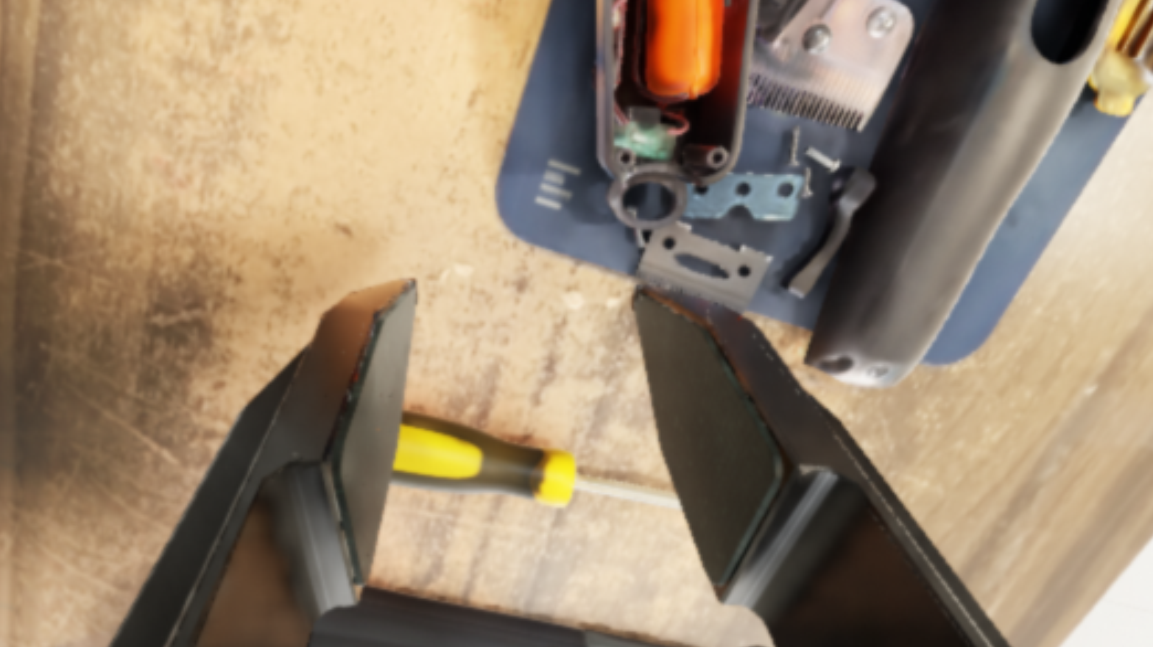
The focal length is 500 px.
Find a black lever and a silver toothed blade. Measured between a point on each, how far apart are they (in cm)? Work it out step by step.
Black lever: pixel (842, 202), depth ≈ 15.6 cm
Silver toothed blade: pixel (785, 67), depth ≈ 14.8 cm
Offset across the image ≈ 4.5 cm
Depth offset = 15.6 - 14.8 = 0.8 cm
Straight-line distance = sqrt(offset across the image^2 + depth offset^2) = sqrt(4.5^2 + 0.8^2) = 4.6 cm
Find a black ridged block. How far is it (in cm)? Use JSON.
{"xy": [778, 5], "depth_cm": 13.7}
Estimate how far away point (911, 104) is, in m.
0.15
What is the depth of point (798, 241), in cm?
16.6
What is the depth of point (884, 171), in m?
0.15
